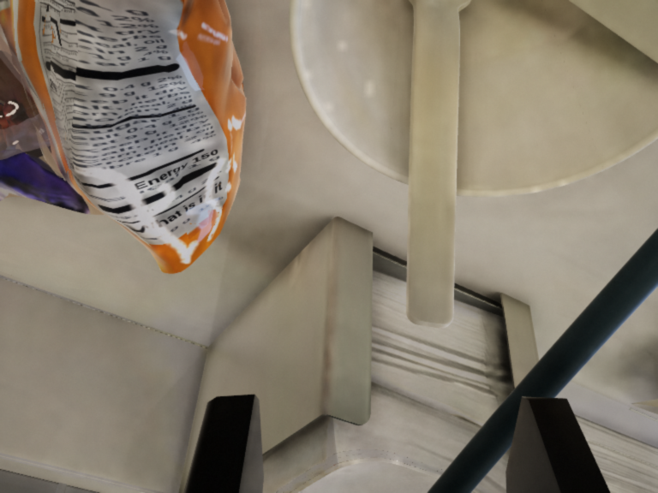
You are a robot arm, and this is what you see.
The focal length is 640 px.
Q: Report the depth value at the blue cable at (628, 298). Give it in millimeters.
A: Around 144 millimeters.
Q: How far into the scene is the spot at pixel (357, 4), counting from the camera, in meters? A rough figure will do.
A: Around 0.17 meters.
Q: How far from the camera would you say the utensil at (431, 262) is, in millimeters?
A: Around 141 millimeters.
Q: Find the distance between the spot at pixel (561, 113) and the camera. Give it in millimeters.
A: Around 164 millimeters.
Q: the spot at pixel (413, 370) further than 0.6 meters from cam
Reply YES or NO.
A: NO.
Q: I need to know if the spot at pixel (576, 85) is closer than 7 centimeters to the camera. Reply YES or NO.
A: NO.
